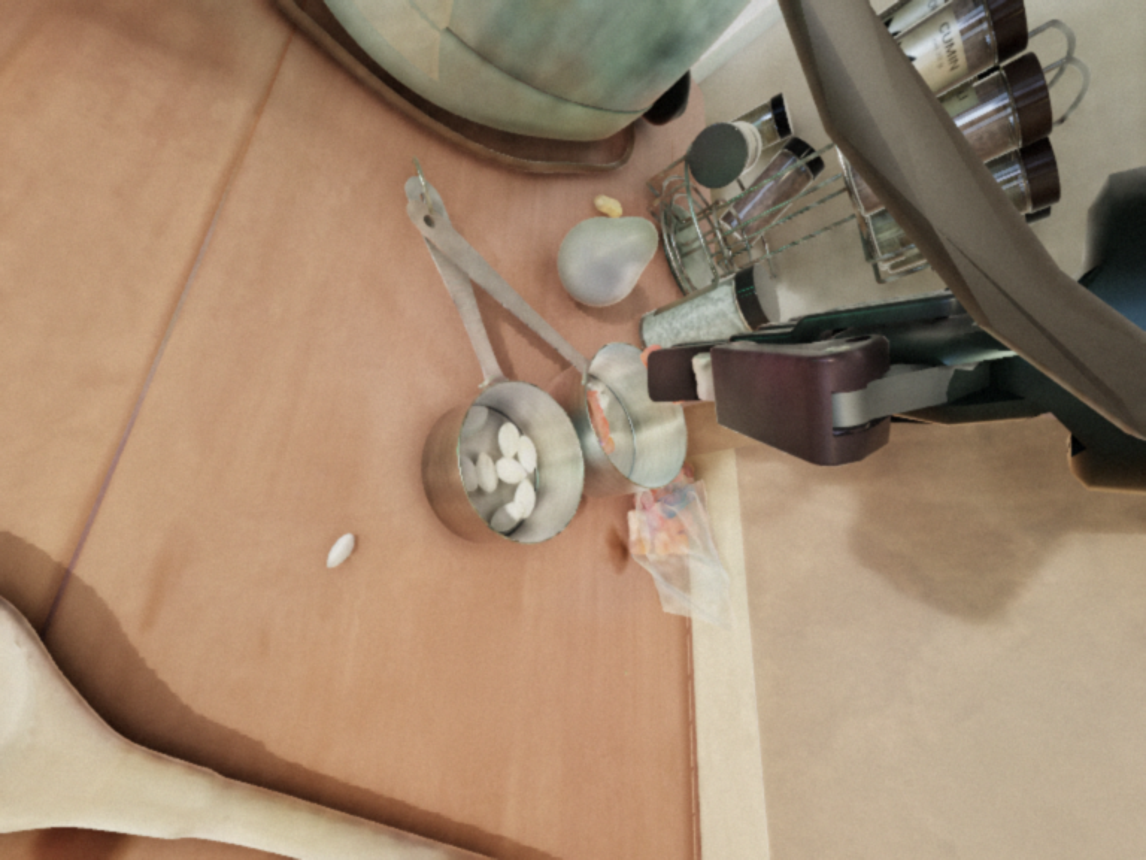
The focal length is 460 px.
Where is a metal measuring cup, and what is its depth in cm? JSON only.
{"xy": [440, 472], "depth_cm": 18.4}
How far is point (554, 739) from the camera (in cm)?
21.9
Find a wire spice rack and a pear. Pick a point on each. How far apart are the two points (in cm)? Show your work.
Wire spice rack: pixel (694, 276), depth: about 43.4 cm
Pear: pixel (614, 260), depth: about 26.0 cm
Difference in the image plane: about 10.4 cm
Depth difference = 43.4 - 26.0 = 17.4 cm
Distance = sqrt(difference in the image plane^2 + depth difference^2) = sqrt(10.4^2 + 17.4^2) = 20.3 cm
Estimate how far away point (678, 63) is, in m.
0.292
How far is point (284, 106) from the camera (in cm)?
18.7
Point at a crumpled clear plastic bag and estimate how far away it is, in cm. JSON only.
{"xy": [681, 563], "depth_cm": 26.0}
